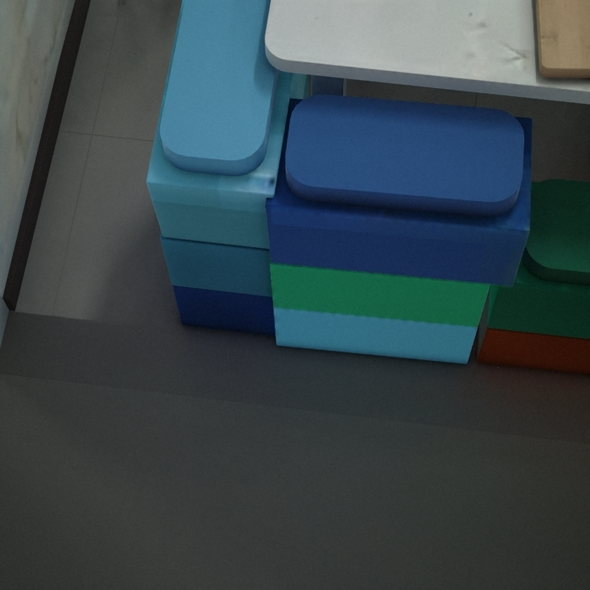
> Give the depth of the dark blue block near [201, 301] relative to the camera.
1.85 m
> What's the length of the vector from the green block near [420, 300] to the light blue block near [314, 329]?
0.20 m
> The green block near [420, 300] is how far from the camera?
1.72 m
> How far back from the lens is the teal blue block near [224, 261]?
1.72 m
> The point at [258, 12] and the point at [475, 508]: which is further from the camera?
the point at [475, 508]
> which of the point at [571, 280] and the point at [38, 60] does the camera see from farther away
the point at [38, 60]
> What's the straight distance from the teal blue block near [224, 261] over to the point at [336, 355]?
0.29 m
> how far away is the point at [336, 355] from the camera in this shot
1.92 m
